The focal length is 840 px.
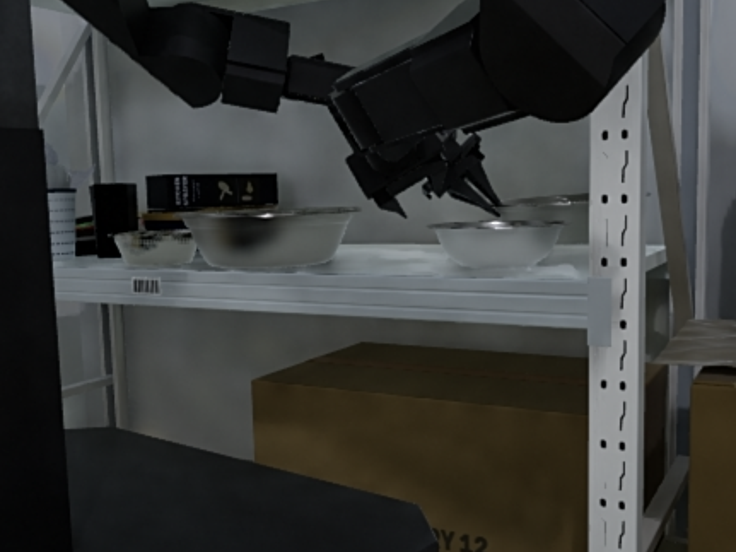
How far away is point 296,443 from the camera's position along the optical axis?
1.187 metres

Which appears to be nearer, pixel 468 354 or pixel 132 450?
pixel 132 450

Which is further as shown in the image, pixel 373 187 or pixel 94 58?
pixel 94 58

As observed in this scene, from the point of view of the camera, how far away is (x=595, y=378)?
837mm

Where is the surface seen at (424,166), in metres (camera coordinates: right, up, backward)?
(0.062, 0.121, -0.941)

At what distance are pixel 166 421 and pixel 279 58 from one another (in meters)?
0.982

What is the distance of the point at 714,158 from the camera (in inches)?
48.93

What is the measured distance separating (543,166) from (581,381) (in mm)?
381

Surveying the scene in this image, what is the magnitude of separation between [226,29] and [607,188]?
22.48 inches

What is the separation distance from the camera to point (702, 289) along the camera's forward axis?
122.2cm

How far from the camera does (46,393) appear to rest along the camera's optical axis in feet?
2.190

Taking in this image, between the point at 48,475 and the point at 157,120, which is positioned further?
the point at 157,120

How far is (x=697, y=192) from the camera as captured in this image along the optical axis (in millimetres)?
1213

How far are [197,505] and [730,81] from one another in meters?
0.939

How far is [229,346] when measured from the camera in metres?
1.703

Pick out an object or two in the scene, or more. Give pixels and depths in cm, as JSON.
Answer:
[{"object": "smallest steel bowl", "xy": [181, 252], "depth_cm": 115.7}, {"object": "small steel bowl", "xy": [492, 245], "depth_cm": 95.4}, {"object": "flat grey-brown sheet", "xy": [707, 346], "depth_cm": 92.7}, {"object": "spray bottle box", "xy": [219, 190], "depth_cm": 145.1}]

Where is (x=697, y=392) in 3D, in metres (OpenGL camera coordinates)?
(0.307, -0.109, -0.799)

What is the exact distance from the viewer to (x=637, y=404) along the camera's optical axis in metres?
0.820
